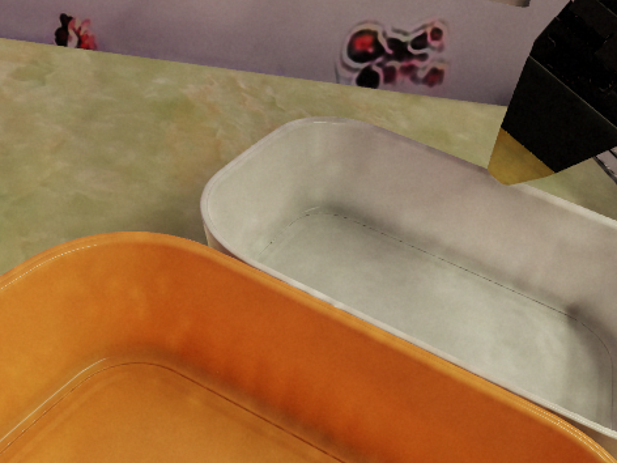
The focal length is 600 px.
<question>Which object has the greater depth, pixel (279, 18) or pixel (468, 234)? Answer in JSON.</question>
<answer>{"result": "pixel (279, 18)"}</answer>
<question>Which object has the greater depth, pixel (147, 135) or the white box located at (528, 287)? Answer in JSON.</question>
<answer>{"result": "pixel (147, 135)"}</answer>
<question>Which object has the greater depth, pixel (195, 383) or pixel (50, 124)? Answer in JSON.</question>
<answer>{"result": "pixel (50, 124)"}</answer>
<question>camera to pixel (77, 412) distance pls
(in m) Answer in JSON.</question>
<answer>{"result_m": 0.254}</answer>
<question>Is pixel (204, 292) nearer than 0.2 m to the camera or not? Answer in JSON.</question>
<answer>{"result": false}</answer>
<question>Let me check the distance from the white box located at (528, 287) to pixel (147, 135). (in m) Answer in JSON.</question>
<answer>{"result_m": 0.286}</answer>
